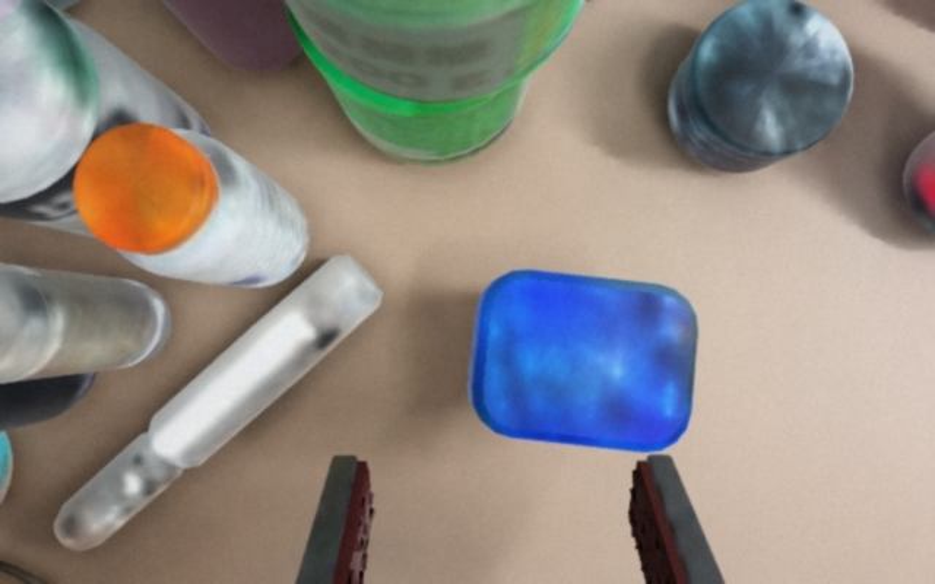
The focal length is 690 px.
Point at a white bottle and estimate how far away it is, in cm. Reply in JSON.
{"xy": [253, 232], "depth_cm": 21.2}
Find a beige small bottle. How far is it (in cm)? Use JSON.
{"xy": [108, 330], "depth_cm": 23.5}
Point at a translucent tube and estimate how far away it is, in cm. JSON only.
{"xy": [196, 405], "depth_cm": 25.9}
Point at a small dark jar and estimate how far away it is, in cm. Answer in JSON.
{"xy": [701, 146], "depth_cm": 26.7}
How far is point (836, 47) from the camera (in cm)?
24.8
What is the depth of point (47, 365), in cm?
20.9
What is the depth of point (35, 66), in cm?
18.3
